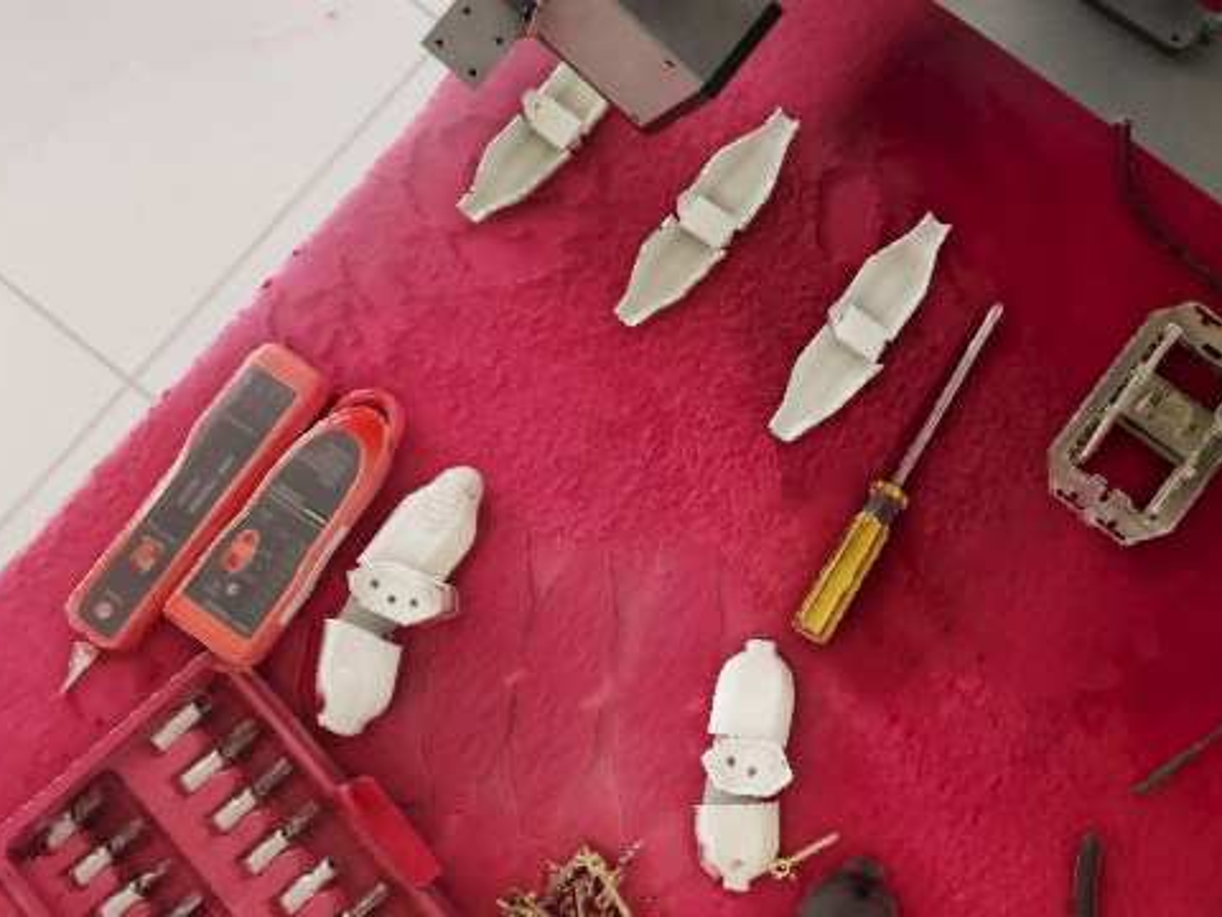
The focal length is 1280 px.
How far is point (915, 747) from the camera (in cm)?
56.4
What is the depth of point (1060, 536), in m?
0.584
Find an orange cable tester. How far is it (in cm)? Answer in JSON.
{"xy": [258, 599], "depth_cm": 54.4}
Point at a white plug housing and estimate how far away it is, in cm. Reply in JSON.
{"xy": [739, 184], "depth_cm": 61.1}
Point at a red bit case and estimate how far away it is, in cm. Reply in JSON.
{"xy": [357, 816], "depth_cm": 53.3}
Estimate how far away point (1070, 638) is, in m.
0.575
